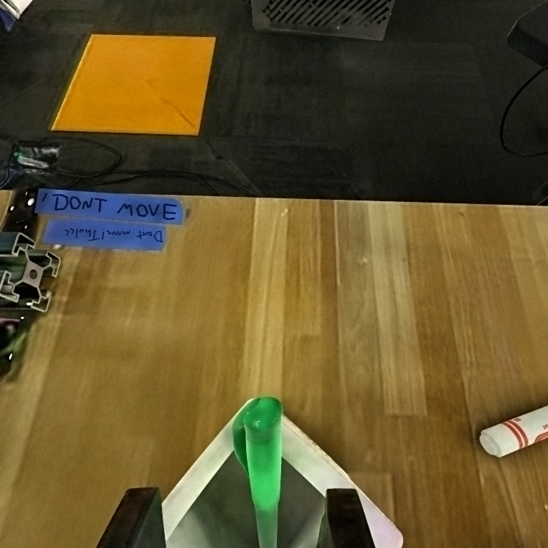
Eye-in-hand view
The sideways correction needed to align the end effector with pixel <487, 263> is 6.8 inches right.
Relative to the jaws, the side-to-side position of pixel <314, 274> is 1.5 inches right.
For alignment with pixel <377, 498>, the direction of travel is right.
